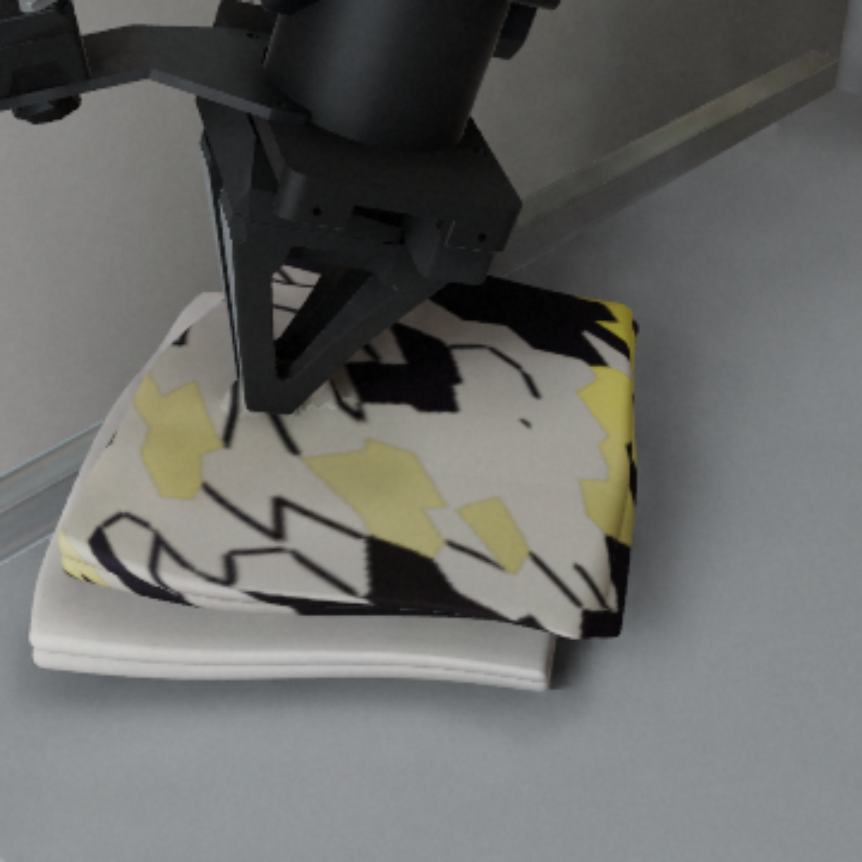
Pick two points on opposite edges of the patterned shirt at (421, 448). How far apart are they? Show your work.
Real size: about 15.3 cm
Endpoints: (119, 425), (636, 465)
Size in the image = sqrt((636 - 119)^2 + (465 - 425)^2) = 519 px
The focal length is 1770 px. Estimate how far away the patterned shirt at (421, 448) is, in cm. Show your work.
Distance = focal length * real size / size in the image = 1770 * 15.3 / 519 = 52.2 cm
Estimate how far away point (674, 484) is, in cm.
58.8
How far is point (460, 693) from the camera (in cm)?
50.0
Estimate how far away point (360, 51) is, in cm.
44.3
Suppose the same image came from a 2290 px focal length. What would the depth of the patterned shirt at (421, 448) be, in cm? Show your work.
Distance = focal length * real size / size in the image = 2290 * 15.3 / 519 = 67.5 cm
